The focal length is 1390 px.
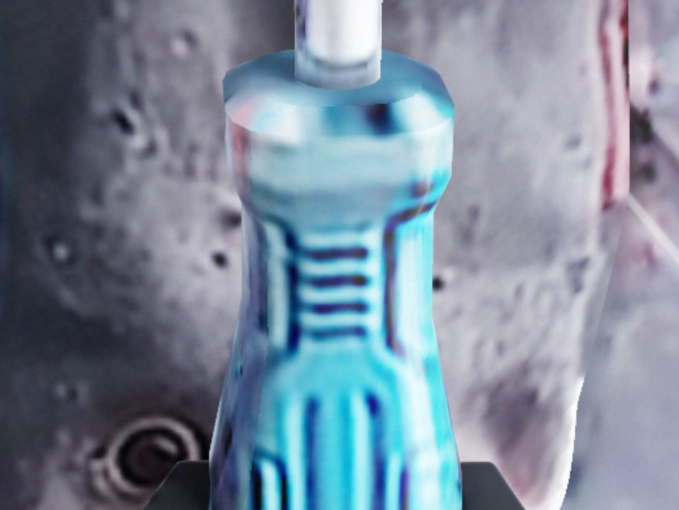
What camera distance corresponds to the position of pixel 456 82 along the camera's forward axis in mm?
151

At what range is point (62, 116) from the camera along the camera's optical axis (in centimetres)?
14.3

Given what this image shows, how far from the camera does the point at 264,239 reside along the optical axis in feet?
0.384

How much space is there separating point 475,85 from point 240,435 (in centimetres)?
5.0

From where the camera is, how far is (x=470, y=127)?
0.154 m

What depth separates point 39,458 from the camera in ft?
0.521

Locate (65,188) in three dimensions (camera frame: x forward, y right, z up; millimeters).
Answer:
(147, -29, 7)

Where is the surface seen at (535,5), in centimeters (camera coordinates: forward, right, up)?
(15.2, 2.1, 2.7)

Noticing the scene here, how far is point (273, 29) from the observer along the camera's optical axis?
13.8cm

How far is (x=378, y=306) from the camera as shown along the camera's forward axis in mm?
119

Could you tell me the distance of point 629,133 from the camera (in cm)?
16.6

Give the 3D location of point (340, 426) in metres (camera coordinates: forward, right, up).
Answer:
(0.122, 0.000, -0.015)

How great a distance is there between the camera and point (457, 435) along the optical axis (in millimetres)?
166
